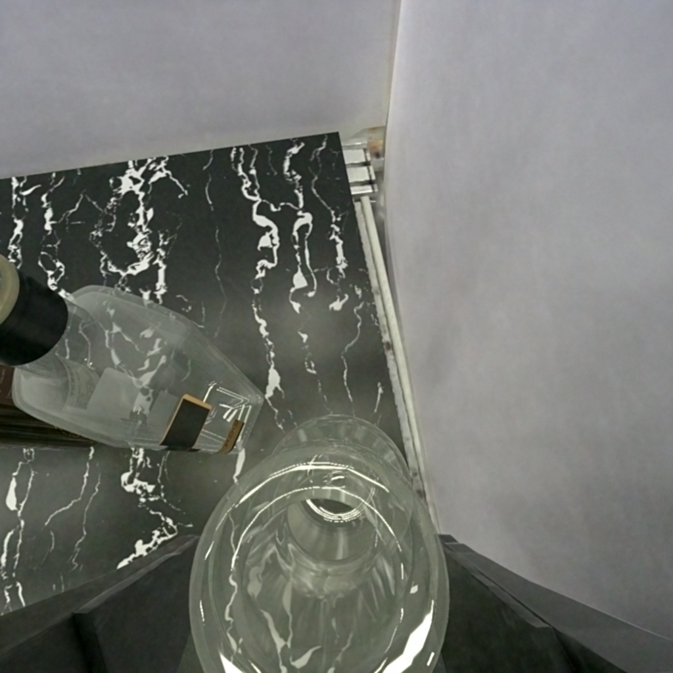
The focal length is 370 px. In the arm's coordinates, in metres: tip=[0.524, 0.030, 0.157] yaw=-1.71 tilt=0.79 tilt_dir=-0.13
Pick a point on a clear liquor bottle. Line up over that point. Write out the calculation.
Clear liquor bottle: at (169, 402)
Spot straight below the gripper: (334, 484)
Error right in the image ~ -0.075 m
Error up in the image ~ 0.044 m
Image right, in the arm's axes = (cos(yaw), sin(yaw)) = (cos(-1.71), sin(-1.71)) = (-0.139, -0.990)
Image up, in the arm's axes = (-sin(yaw), cos(yaw)) = (0.990, -0.139)
Move = error right * image right + error up * image up = -0.075 * (-0.139, -0.990) + 0.044 * (0.990, -0.139) = (0.054, 0.068) m
Target = tip + move = (0.524, 0.030) + (0.054, 0.068) = (0.578, 0.098) m
Distance to move = sqrt(0.054**2 + 0.068**2) = 0.087 m
Lined up before the move (within 0.02 m)? 0.087 >= 0.02, so no
